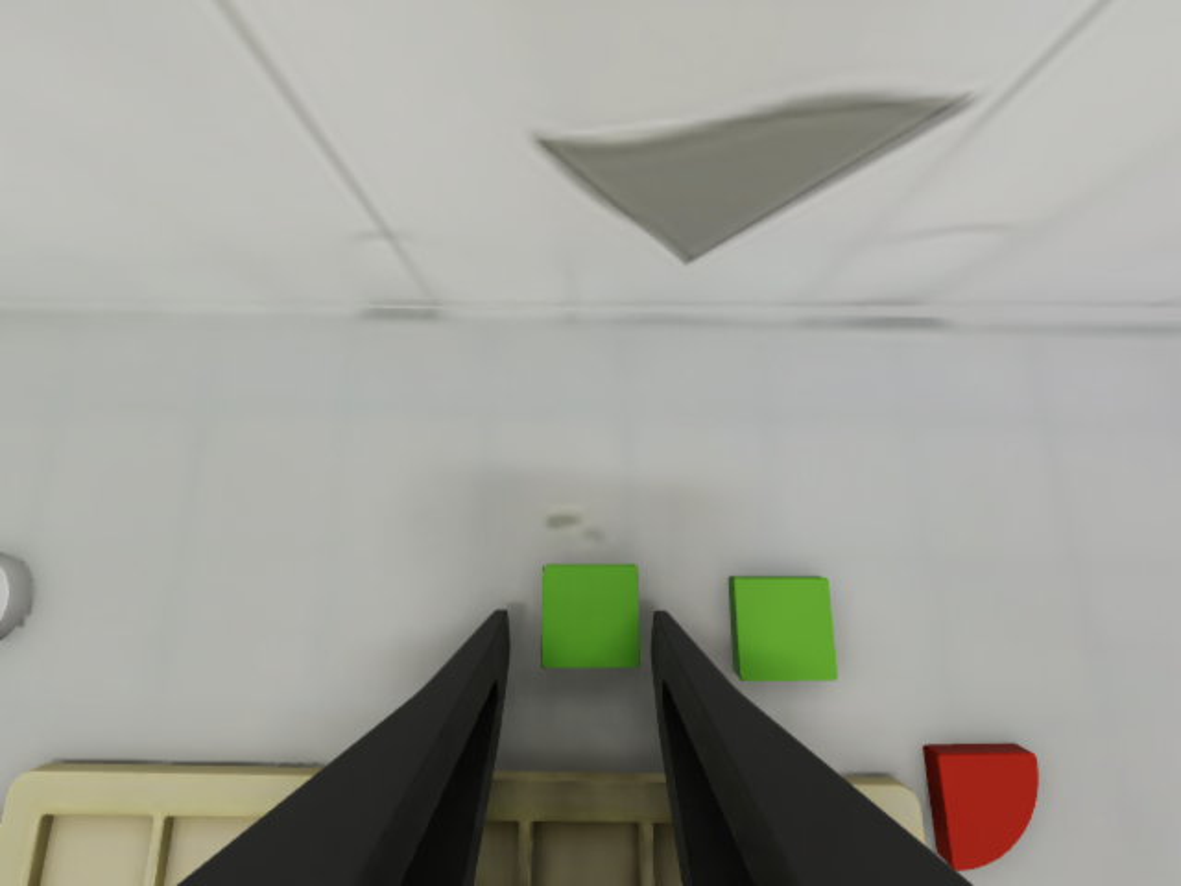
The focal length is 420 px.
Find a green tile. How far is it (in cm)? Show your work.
Pixel: (587, 634)
Edge pixels: (590, 563), (590, 667)
Span in the image = 667 - 563 = 104 px
Real span ≈ 2.5 cm
Distance from the camera = focal length * real span / span in the image = 420 * 2.5 / 104 = 10.1 cm
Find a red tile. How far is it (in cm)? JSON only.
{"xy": [973, 835], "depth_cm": 9.9}
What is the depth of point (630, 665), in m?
0.105
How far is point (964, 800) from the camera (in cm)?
10.0
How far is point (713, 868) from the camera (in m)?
0.071
